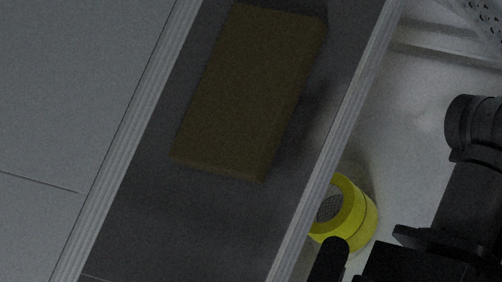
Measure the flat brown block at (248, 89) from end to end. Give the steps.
Physical size ≈ 30.7 cm
Edge pixels: (213, 173), (282, 10)
Size in pixels = √((282 − 213)² + (173 − 10)²) = 177 px
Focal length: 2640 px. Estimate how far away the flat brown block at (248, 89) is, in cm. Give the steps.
Depth = focal length × physical size / size in pixels = 2640 × 30.7 / 177 = 457.9 cm
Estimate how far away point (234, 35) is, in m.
4.538
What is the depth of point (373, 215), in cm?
485.4
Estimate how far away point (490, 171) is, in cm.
411.2
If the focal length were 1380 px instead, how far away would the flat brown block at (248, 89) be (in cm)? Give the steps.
Depth = focal length × physical size / size in pixels = 1380 × 30.7 / 177 = 239.4 cm
